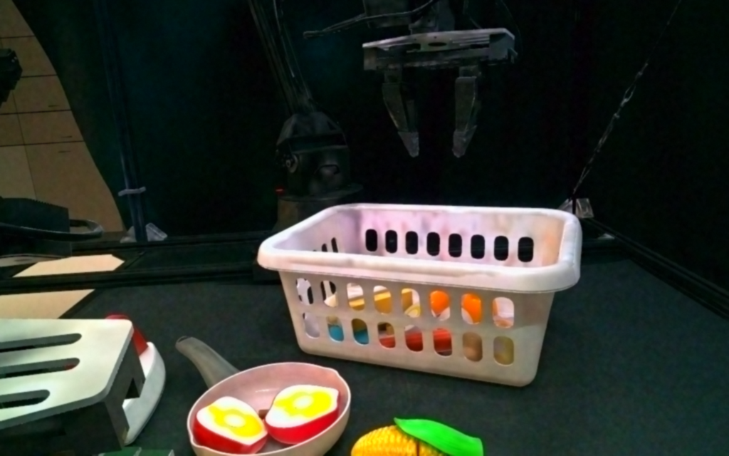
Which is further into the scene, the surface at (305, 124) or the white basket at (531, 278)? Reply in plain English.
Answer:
Between the surface at (305, 124) and the white basket at (531, 278), the object deeper in the scene is the surface at (305, 124).
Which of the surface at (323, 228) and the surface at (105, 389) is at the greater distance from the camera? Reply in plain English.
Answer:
Of the surface at (323, 228) and the surface at (105, 389), the one farther from the camera is the surface at (323, 228).
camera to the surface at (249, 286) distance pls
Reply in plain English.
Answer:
The distance from the camera to the surface at (249, 286) is 70 centimeters.
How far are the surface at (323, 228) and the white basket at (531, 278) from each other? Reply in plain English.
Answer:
As the crow flies, the surface at (323, 228) to the white basket at (531, 278) is 27 centimeters.
